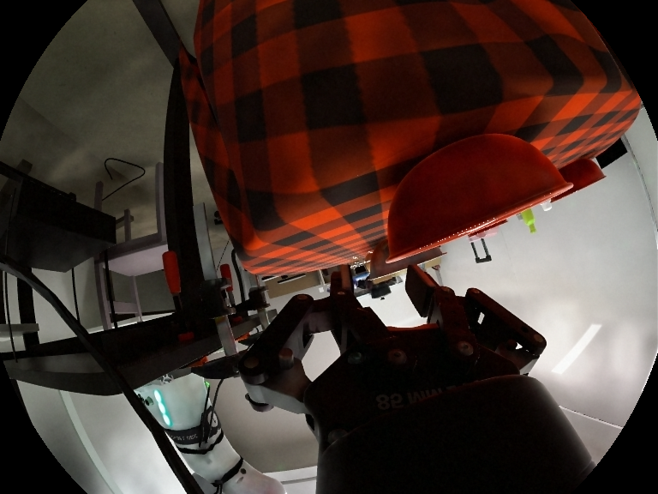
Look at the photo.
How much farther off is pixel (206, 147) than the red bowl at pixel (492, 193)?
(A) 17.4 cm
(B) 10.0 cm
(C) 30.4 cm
(A) 17.4 cm
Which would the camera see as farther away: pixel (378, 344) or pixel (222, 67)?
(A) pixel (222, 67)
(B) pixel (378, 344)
(A) pixel (222, 67)
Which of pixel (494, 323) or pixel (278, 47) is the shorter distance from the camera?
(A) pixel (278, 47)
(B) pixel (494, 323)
(B) pixel (494, 323)
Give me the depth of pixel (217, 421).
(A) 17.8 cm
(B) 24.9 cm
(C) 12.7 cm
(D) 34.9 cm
(D) 34.9 cm
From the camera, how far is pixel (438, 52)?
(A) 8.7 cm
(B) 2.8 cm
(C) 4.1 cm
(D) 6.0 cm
(A) 8.7 cm
